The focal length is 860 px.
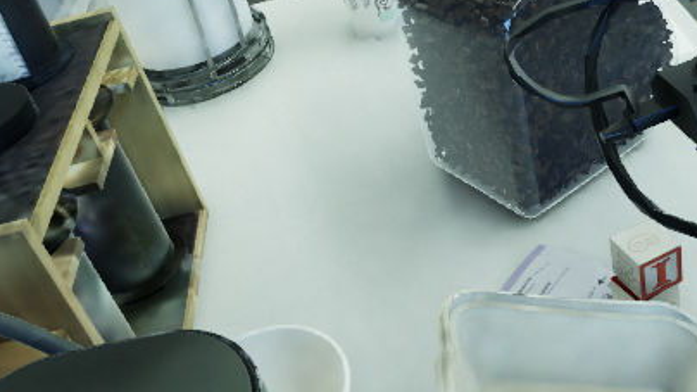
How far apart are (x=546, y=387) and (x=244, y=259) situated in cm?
29.6

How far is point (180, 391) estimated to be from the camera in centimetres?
29.7

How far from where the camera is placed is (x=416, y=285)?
0.618 metres

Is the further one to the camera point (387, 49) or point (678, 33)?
point (387, 49)

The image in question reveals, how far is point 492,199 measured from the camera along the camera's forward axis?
0.669 meters

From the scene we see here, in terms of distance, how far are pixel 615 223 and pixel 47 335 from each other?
409 millimetres

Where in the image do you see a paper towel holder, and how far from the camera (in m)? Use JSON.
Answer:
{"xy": [254, 35], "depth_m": 0.935}

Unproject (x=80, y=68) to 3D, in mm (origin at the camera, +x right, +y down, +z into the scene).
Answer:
(-178, -85, 579)

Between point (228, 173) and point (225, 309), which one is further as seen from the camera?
point (228, 173)

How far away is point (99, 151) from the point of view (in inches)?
21.98

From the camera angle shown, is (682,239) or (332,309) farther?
(332,309)

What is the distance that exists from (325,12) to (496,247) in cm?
48.1

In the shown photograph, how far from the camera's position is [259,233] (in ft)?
2.342

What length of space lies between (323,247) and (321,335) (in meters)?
0.238

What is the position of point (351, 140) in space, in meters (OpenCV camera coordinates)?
(0.003, -0.051, 0.786)

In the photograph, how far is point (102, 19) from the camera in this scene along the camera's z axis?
2.080ft

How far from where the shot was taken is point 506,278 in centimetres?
60.0

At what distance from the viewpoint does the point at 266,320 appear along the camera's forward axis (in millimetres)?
633
